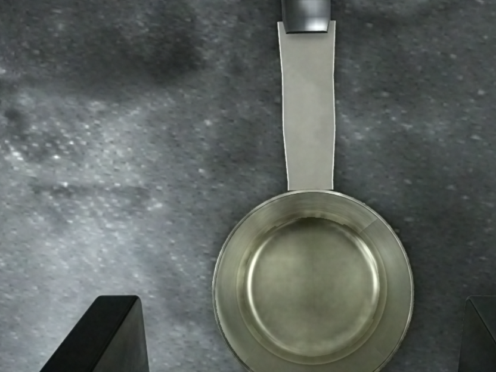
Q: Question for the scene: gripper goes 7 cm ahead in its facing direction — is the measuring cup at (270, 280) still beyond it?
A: no
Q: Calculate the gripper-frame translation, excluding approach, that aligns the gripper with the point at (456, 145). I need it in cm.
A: right 4.1, then up 2.6
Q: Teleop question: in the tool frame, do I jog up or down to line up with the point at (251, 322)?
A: down
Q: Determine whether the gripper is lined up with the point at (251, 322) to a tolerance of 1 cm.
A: no
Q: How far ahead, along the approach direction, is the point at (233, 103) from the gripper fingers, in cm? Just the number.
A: 4.9
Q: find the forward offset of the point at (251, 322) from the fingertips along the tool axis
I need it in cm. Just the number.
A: 2.7
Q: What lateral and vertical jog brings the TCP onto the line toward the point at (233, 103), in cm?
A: left 1.8, then up 3.7
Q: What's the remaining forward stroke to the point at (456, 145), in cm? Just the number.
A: 4.7
